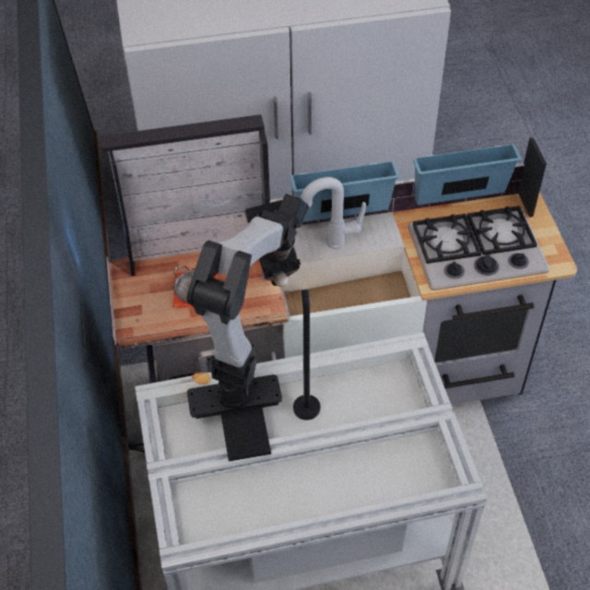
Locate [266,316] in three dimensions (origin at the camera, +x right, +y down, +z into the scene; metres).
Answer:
(-0.064, 0.049, 2.265)

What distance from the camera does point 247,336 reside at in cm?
232.0

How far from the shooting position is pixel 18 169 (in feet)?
11.093

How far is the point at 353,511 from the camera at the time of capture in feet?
6.521

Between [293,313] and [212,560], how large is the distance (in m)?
0.693

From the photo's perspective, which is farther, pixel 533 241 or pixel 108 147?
pixel 533 241

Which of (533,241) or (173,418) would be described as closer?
(173,418)

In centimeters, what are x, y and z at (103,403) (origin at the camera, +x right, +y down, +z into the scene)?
(-47.3, 26.8, 245.8)

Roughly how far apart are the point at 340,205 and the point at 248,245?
1.683 ft

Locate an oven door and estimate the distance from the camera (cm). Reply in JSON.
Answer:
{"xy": [485, 330], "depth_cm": 250.5}

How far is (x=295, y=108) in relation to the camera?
9.462 feet

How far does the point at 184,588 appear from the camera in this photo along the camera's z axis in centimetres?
201.1

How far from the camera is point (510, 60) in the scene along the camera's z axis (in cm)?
372.3

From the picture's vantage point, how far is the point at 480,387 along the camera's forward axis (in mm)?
2695

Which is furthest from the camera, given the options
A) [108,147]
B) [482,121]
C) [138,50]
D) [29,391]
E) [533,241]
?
[482,121]

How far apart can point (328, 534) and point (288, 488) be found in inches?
5.81

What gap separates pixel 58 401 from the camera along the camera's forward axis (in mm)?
1894

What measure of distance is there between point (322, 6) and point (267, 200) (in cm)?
75.3

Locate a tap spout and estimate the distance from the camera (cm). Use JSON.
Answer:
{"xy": [334, 186], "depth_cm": 226.9}
